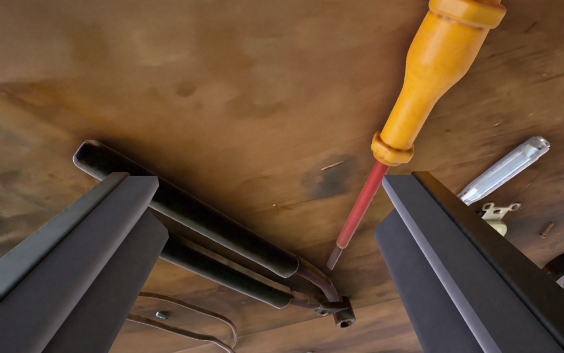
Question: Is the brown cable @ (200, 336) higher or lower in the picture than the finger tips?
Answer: lower

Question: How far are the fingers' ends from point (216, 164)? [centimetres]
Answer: 11.1

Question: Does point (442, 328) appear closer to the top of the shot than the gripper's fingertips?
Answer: no

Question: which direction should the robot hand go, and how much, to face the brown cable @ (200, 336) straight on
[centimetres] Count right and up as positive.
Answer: [-6.1, -17.6]

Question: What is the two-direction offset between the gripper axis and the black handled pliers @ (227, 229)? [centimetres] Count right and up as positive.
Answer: [-3.3, -7.8]

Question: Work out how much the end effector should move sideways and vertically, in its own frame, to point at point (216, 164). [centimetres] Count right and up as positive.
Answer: [-3.7, -3.3]

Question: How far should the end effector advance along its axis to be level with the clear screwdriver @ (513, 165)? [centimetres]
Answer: 11.8

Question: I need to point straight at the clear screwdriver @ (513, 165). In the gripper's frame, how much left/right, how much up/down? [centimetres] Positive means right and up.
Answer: [16.1, -4.2]

